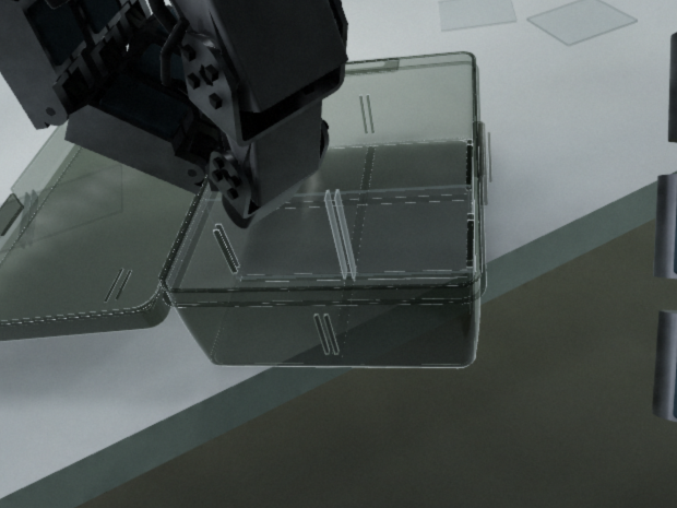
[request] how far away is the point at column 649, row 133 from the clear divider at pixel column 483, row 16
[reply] About 16.7 centimetres apart.
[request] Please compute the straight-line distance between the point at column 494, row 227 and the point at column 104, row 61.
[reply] About 18.8 centimetres, straight-line.
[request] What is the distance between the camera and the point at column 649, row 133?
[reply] Roughly 34.3 centimetres.
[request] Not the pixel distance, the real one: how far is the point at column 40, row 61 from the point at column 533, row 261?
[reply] The distance is about 22.2 centimetres.
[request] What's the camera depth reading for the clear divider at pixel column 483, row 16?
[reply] The depth is 46.3 centimetres.
